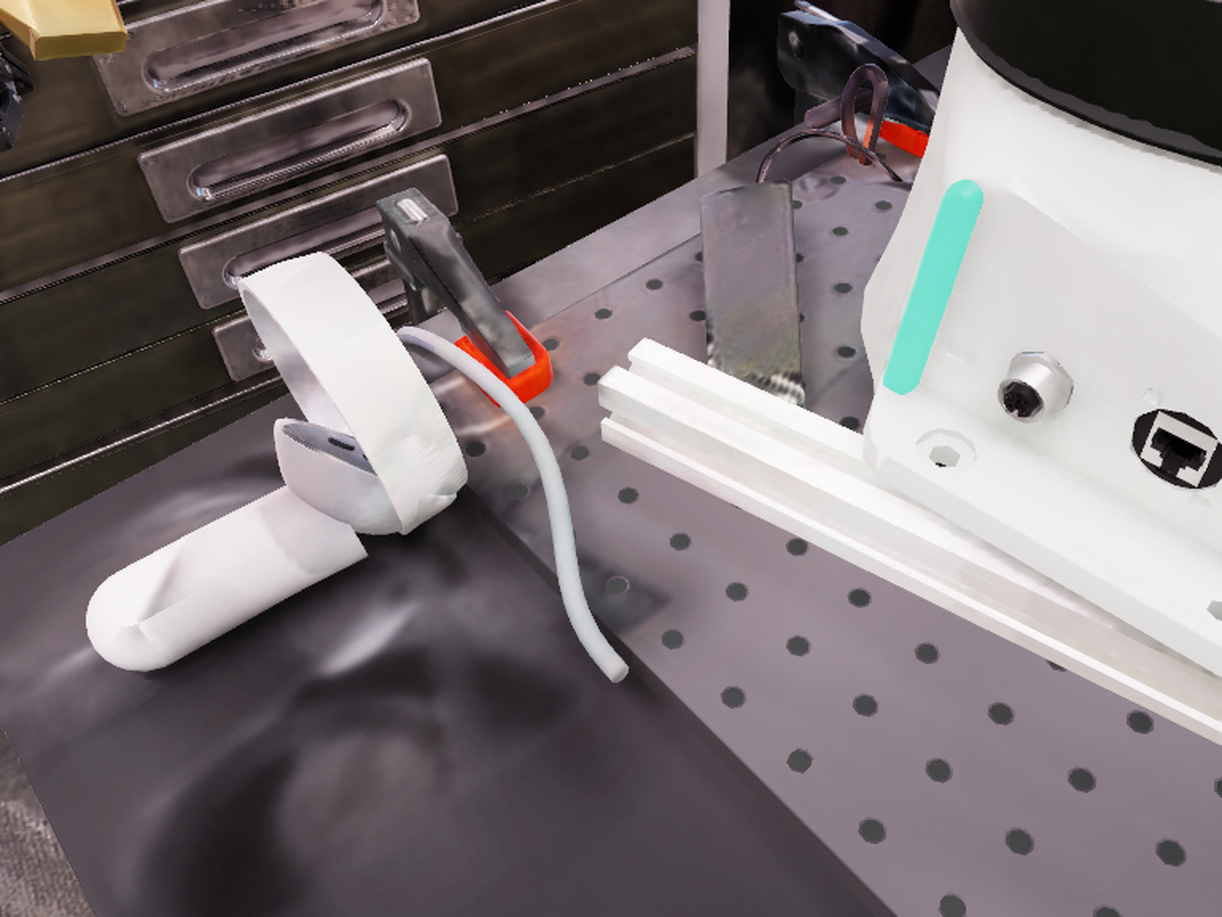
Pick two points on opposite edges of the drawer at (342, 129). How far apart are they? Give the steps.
Actual size ~ 7.1 cm
Endpoints: (322, 71), (355, 165)
Size in the image = sqrt((355 - 322)**2 + (165 - 71)**2) = 100 px
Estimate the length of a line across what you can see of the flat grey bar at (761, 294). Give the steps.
Actual size ~ 3.3 cm
Endpoints: (705, 298), (798, 293)
Size in the image = sqrt((798 - 705)**2 + (298 - 293)**2) = 93 px
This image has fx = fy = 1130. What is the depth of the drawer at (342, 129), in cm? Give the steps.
Depth = focal length * actual size / size in the image = 1130 * 7.1 / 100 = 80.2 cm
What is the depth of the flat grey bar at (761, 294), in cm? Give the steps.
Depth = focal length * actual size / size in the image = 1130 * 3.3 / 93 = 40.1 cm
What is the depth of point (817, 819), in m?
0.291
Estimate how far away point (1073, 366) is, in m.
0.282
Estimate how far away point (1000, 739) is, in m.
0.303
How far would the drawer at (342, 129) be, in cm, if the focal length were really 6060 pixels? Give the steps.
Depth = focal length * actual size / size in the image = 6060 * 7.1 / 100 = 430.3 cm
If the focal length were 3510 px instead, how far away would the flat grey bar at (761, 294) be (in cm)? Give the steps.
Depth = focal length * actual size / size in the image = 3510 * 3.3 / 93 = 124.5 cm
